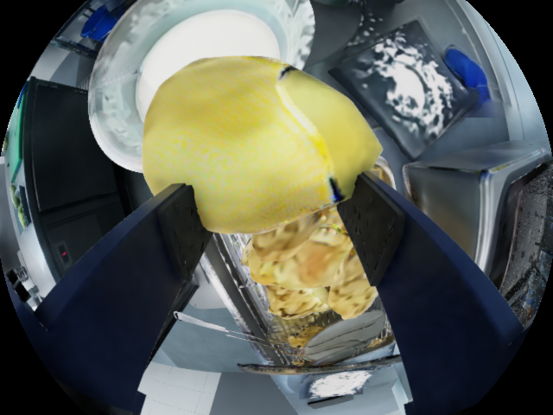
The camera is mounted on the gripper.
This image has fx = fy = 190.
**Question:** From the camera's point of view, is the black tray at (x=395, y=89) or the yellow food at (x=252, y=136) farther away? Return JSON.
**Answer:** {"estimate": "black tray"}

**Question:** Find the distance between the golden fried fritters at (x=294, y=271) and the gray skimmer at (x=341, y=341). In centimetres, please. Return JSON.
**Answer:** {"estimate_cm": 21.3}

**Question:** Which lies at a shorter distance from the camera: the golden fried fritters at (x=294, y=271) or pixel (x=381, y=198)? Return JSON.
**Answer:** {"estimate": "pixel (x=381, y=198)"}

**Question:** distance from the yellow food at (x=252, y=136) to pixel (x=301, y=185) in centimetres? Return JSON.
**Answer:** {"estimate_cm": 2.1}

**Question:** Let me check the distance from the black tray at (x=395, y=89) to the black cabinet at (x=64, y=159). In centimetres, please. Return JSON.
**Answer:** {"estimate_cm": 133.1}

